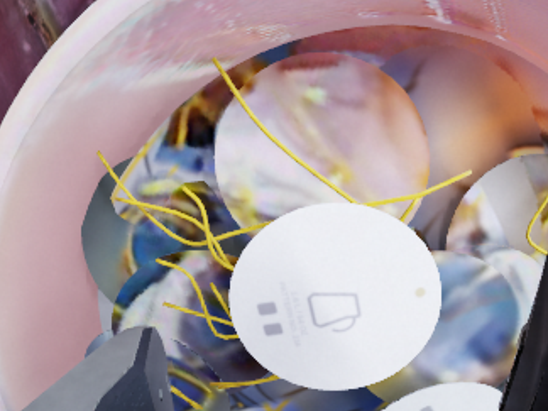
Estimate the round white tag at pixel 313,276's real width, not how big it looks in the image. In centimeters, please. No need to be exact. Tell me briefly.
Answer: About 5 cm.
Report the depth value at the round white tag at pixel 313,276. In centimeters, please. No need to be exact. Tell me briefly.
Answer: Its depth is about 9 cm.
